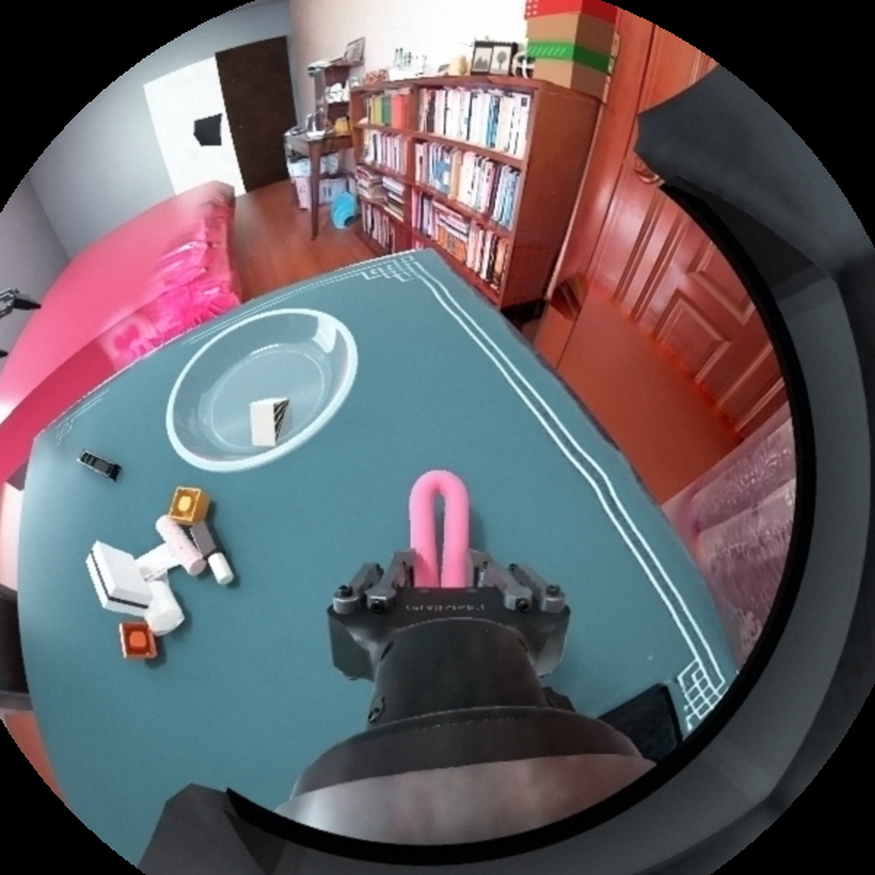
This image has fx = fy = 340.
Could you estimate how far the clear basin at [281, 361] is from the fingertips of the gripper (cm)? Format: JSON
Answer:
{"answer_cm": 30.1}
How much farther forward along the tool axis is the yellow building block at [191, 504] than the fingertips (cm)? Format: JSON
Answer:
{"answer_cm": 3.8}
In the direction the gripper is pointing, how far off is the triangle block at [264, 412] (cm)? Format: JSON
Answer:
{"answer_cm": 8.4}
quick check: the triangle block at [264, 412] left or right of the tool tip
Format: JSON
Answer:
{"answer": "left"}
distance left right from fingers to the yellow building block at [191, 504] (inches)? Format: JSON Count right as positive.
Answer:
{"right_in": -9.1}
